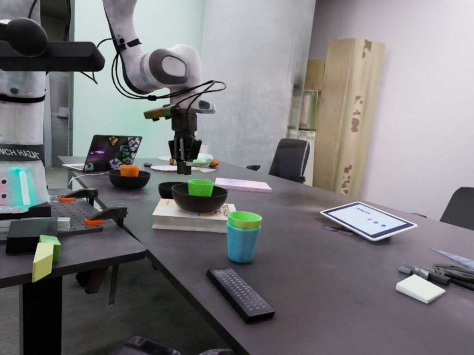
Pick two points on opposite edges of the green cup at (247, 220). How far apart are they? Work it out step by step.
Actual size ≈ 7.5 cm
Opposite edges: (227, 218), (260, 222)
Size in pixels = √((260 - 227)² + (222 - 218)²) = 33 px
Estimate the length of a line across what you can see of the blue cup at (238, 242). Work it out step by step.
Actual size ≈ 6.4 cm
Opposite edges: (227, 241), (255, 244)
Size in pixels = √((255 - 227)² + (244 - 241)²) = 28 px
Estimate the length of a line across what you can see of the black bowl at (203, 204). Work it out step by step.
Actual size ≈ 15.3 cm
Opposite edges: (173, 197), (225, 200)
Size in pixels = √((225 - 173)² + (200 - 197)²) = 52 px
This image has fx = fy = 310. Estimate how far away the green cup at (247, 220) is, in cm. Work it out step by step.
Distance from the camera = focal length × actual size / size in pixels = 310 × 7.5 / 33 = 70.5 cm
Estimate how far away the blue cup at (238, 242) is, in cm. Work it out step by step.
Distance from the camera = focal length × actual size / size in pixels = 310 × 6.4 / 28 = 70.9 cm
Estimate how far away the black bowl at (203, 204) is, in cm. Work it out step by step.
Distance from the camera = focal length × actual size / size in pixels = 310 × 15.3 / 52 = 91.2 cm
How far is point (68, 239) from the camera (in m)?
0.68
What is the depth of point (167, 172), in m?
1.81
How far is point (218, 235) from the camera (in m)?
0.87
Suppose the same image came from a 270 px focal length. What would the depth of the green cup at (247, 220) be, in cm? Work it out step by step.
Distance from the camera = focal length × actual size / size in pixels = 270 × 7.5 / 33 = 61.4 cm
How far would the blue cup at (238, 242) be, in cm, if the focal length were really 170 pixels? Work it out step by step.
Distance from the camera = focal length × actual size / size in pixels = 170 × 6.4 / 28 = 38.9 cm
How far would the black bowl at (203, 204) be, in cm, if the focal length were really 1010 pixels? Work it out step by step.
Distance from the camera = focal length × actual size / size in pixels = 1010 × 15.3 / 52 = 297.2 cm
